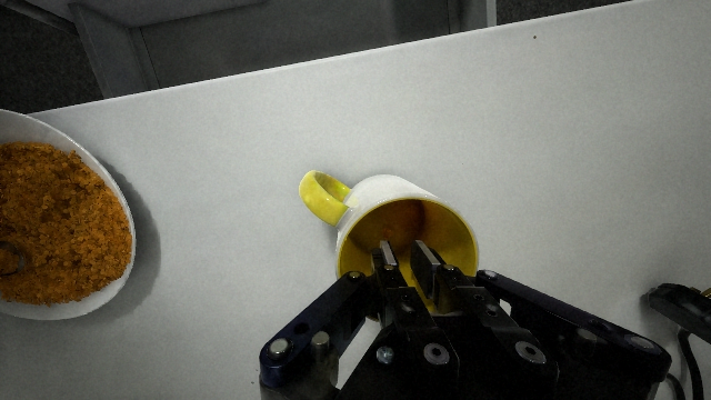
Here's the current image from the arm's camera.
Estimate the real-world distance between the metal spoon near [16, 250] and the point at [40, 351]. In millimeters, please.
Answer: Approx. 128 millimeters
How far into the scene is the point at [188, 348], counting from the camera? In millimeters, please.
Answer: Approx. 246 millimeters
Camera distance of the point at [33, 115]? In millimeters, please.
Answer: Approx. 192 millimeters
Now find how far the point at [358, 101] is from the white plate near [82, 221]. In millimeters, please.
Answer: Approx. 263 millimeters
